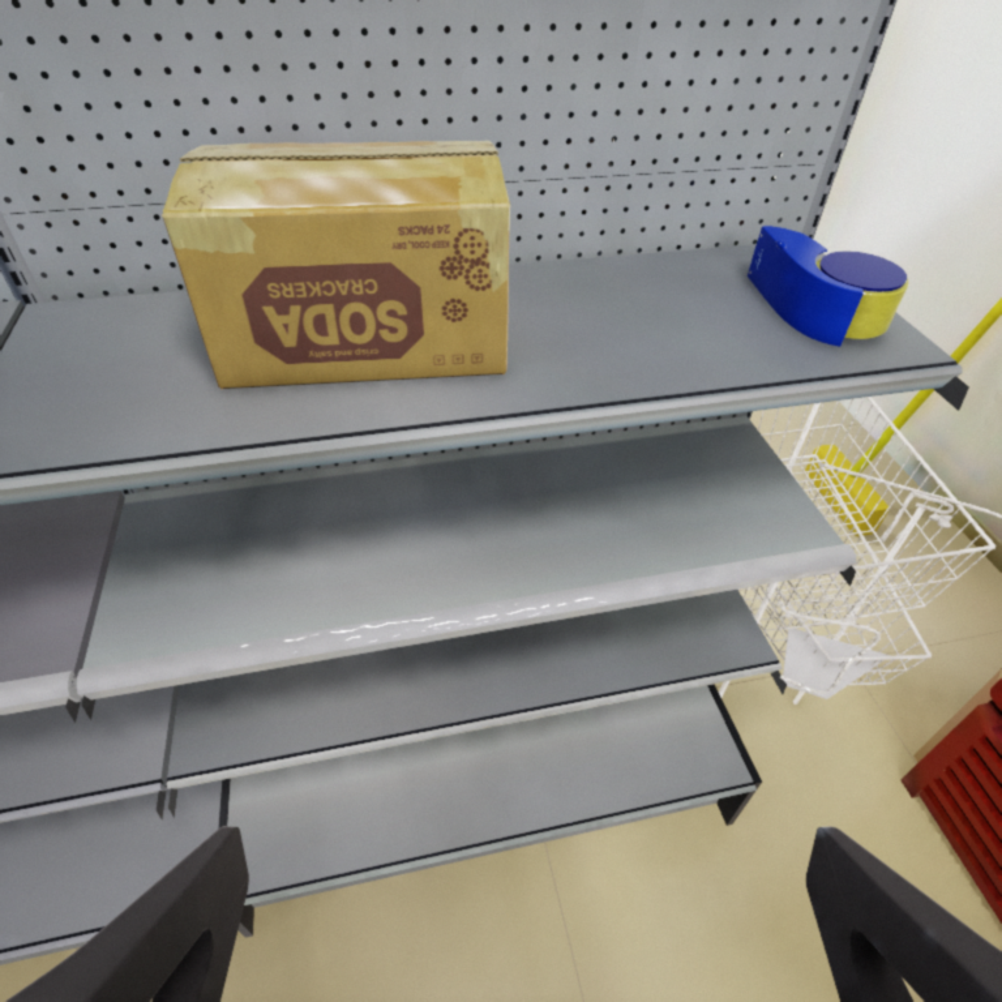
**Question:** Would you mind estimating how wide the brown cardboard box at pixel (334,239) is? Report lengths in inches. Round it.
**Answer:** Maybe 10 in.

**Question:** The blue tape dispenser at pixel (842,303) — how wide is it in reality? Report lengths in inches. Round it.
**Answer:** I'd estimate 4 in.

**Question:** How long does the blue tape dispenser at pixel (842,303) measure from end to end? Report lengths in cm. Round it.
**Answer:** That's around 16 cm.

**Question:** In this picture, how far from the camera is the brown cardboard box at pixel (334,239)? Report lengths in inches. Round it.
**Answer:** Depth: 20 in.

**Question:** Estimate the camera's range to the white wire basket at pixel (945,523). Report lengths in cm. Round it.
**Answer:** About 97 cm.

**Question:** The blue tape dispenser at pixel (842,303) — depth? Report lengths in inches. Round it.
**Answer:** Around 25 in.

